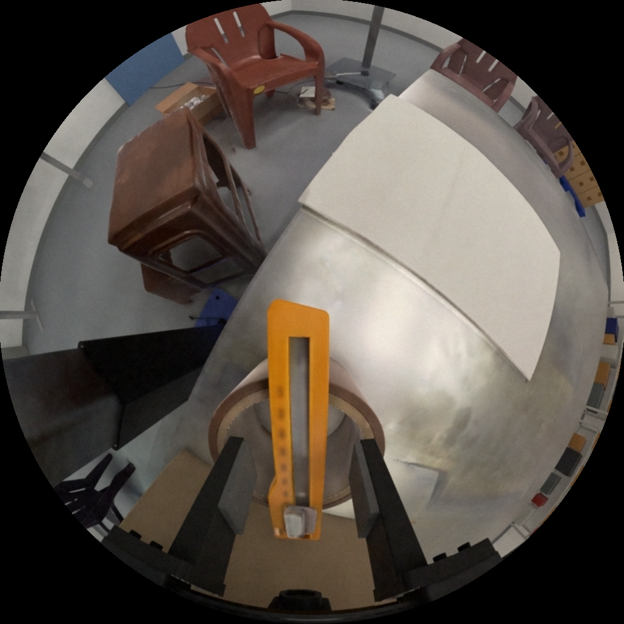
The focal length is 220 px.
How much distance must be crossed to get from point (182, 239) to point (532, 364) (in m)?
0.742

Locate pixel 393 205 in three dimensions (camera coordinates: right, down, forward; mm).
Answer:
(74, -97, 170)

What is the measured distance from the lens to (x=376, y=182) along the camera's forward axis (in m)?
0.170

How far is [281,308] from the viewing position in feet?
0.284

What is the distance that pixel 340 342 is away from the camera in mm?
176

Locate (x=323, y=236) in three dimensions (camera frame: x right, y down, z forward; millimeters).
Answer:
(10, -64, 176)

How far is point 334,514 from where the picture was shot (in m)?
0.175

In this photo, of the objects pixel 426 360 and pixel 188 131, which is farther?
pixel 188 131

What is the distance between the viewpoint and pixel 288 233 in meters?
0.176

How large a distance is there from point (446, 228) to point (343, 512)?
33.3 centimetres

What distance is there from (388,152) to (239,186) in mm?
1082

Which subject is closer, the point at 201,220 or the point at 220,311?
the point at 201,220

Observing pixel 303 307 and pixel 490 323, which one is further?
pixel 490 323

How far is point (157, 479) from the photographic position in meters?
0.115

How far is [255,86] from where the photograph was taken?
22.67 inches

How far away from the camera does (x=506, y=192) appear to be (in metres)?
0.172

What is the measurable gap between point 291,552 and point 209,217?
0.604 meters
